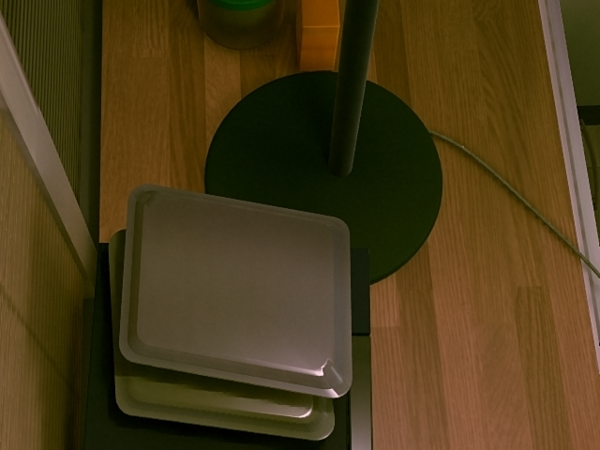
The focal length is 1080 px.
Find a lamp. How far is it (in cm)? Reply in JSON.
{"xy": [358, 39], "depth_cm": 107.9}
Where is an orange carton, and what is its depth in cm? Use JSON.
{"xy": [317, 15], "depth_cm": 139.9}
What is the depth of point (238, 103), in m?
1.46
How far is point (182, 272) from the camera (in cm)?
100.0
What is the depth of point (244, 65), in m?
1.50
